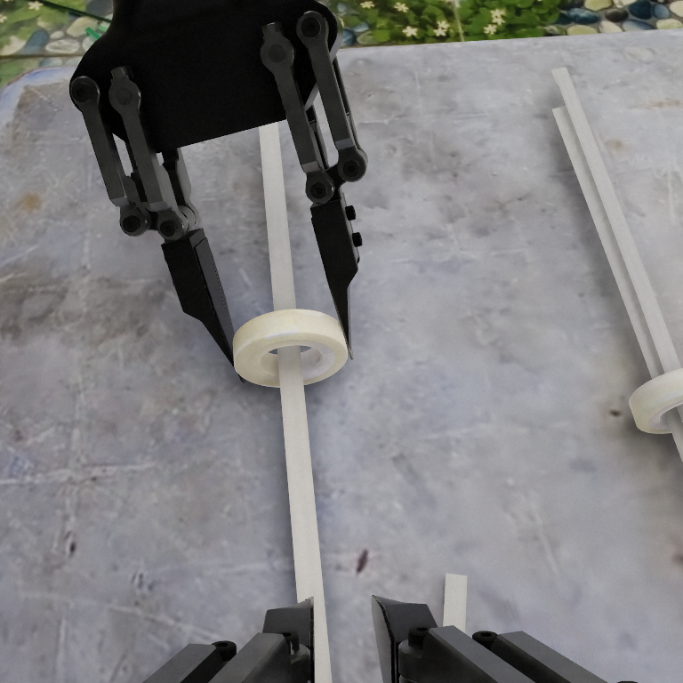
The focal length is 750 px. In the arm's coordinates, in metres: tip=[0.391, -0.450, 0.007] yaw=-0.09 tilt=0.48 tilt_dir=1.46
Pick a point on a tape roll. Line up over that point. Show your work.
Tape roll: at (256, 330)
Going straight down, the gripper lands at: (338, 626)
Offset right in the picture ≈ -0.027 m
Offset up in the picture ≈ 0.096 m
Picture right, in the arm's axes = (cos(yaw), sin(yaw)) = (cos(-0.09), sin(-0.09)) = (0.996, -0.090)
Picture up, in the arm's axes = (-sin(yaw), cos(yaw)) = (0.090, 0.996)
Move = offset right × picture right + offset up × picture up = -0.027 × (0.996, -0.090) + 0.096 × (0.090, 0.996) = (-0.018, 0.098) m
Target = tip + move = (0.391, -0.450) + (-0.018, 0.098) = (0.373, -0.352) m
Distance to move = √((-0.018)² + 0.098²) = 0.100 m
Already lined up (within 0.02 m)? 0.100 ≥ 0.02, so no
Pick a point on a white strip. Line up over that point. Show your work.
White strip: at (457, 587)
Going straight down, the gripper lands at: (338, 626)
Offset right in the picture ≈ 0.042 m
Offset up in the picture ≈ 0.012 m
Picture right, in the arm's axes = (cos(yaw), sin(yaw)) = (cos(-0.09), sin(-0.09)) = (0.996, -0.090)
Picture up, in the arm's axes = (-sin(yaw), cos(yaw)) = (0.090, 0.996)
Move = offset right × picture right + offset up × picture up = 0.042 × (0.996, -0.090) + 0.012 × (0.090, 0.996) = (0.043, 0.008) m
Target = tip + move = (0.391, -0.450) + (0.043, 0.008) = (0.434, -0.442) m
Distance to move = √(0.043² + 0.008²) = 0.044 m
Already lined up (within 0.02 m)? 0.044 ≥ 0.02, so no
